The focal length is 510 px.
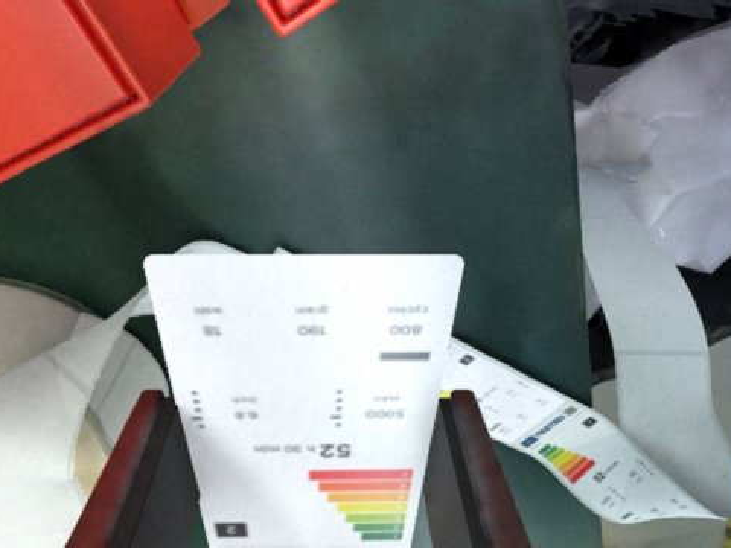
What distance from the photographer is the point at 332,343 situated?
0.083 meters

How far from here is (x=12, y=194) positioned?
0.217m

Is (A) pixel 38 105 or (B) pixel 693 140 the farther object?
(B) pixel 693 140

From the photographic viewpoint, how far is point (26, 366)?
0.623 feet

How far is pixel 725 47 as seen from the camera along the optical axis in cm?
38.7

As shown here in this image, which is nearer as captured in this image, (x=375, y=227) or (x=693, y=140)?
(x=375, y=227)

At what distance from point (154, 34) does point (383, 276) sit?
0.258 feet

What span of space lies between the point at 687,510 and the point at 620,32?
1.833 ft

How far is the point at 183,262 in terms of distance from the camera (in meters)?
0.072

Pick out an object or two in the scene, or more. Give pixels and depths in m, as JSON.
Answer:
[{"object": "white label strip", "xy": [599, 466], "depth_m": 0.321}]

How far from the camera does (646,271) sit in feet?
1.122

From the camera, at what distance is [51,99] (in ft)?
0.298

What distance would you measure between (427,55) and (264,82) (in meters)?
0.065

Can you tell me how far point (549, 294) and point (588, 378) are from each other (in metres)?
0.072

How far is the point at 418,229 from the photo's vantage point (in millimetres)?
241

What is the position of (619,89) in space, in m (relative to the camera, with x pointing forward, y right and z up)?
(0.404, 0.195, 0.143)

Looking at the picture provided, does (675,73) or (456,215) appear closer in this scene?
(456,215)

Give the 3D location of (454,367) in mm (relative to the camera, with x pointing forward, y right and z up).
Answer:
(286, 49, -52)
